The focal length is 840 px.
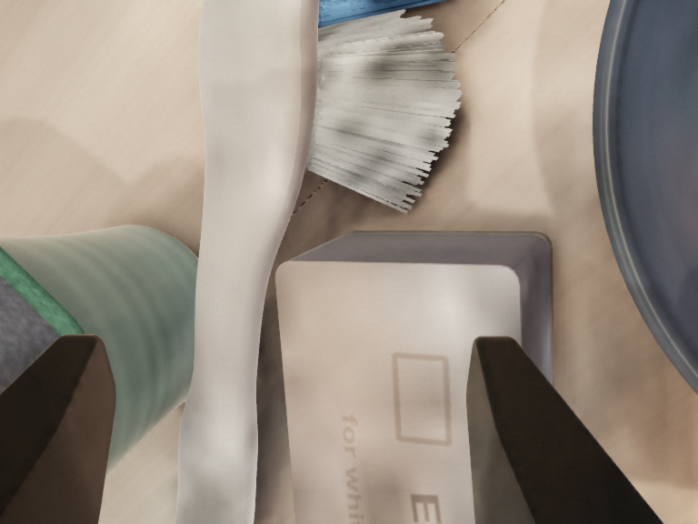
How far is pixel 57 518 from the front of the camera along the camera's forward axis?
0.251 ft

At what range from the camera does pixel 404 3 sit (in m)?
0.185

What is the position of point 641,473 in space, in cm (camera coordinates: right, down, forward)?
(7.6, 5.5, 21.7)

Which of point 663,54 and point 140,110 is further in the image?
point 140,110

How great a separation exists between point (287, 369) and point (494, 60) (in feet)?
0.302

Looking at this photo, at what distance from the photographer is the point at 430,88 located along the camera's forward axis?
0.195 meters

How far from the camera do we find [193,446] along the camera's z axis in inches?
9.24

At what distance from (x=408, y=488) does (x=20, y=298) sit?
0.096 metres

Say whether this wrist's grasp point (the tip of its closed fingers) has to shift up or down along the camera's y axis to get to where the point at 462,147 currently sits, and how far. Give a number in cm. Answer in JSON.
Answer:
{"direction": "up", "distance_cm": 4.1}

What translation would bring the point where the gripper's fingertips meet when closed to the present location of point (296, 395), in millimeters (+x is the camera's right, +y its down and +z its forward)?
(-6, 20, 109)

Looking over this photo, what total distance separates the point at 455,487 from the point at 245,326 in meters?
0.065

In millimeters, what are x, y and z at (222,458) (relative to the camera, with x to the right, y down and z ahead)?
(-35, 54, 231)

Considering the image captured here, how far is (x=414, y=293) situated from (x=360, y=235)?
4.3 centimetres

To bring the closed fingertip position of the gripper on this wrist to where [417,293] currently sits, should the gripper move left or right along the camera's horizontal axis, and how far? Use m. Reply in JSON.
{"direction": "right", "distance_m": 0.022}

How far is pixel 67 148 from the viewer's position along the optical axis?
26.5 cm

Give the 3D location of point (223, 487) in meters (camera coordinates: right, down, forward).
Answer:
(-0.035, 0.063, 0.235)

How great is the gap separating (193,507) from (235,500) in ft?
0.053

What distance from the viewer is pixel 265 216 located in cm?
20.0

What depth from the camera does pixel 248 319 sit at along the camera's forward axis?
210 millimetres

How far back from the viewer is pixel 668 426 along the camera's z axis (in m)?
0.211

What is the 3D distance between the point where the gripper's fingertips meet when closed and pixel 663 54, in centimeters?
10.5

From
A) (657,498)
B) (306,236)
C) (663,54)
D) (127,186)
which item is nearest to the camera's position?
(663,54)

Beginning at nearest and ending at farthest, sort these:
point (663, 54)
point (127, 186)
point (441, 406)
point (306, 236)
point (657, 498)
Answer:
point (663, 54)
point (441, 406)
point (657, 498)
point (306, 236)
point (127, 186)

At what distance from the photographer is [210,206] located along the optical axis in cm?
20.6

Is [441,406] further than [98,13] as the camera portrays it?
No

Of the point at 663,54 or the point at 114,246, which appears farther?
the point at 114,246

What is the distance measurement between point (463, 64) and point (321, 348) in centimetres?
8.0
